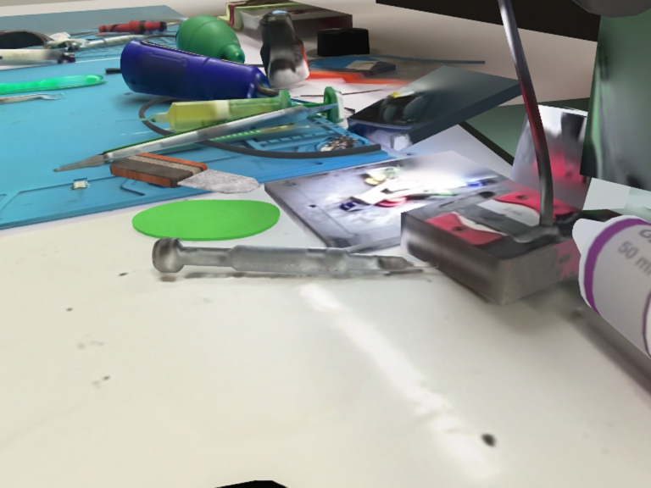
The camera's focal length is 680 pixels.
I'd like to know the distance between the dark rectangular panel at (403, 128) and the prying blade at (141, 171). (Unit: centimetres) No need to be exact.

16

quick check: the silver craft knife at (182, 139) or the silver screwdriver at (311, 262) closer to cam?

silver screwdriver

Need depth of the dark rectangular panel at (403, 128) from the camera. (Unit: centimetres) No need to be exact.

43

